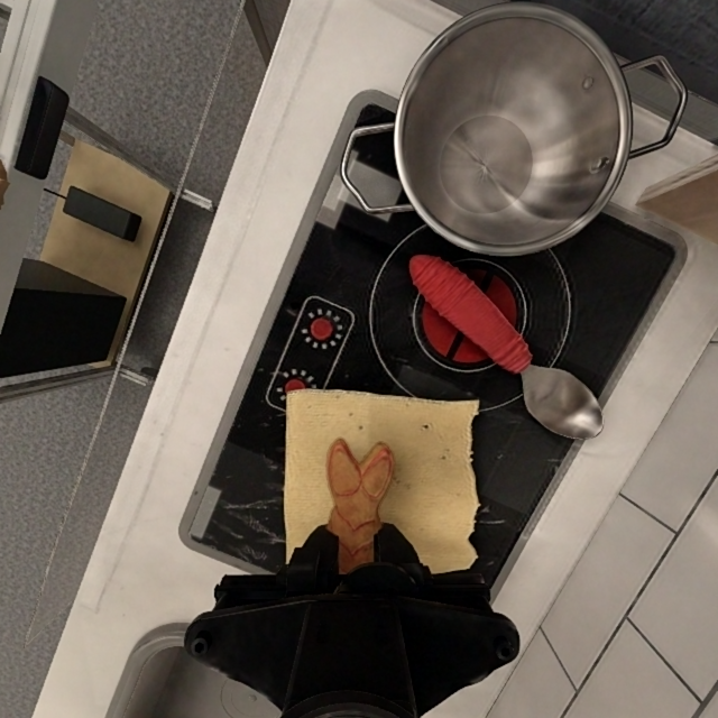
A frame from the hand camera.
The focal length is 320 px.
The distance from the camera to the spoon at (571, 405) is 0.177 m.
The distance from the camera to the silver metal wok at (552, 144) is 0.159 m.
The distance from the camera to point (597, 182) is 0.144 m.
The distance from the camera to point (633, 681) is 0.148 m.
The distance from the camera to the orange toy at (365, 521) is 0.146 m.
The distance from the camera to point (450, 368) is 0.179 m.
From the camera, point (189, 27) is more distant than point (636, 511) by 0.559 m.
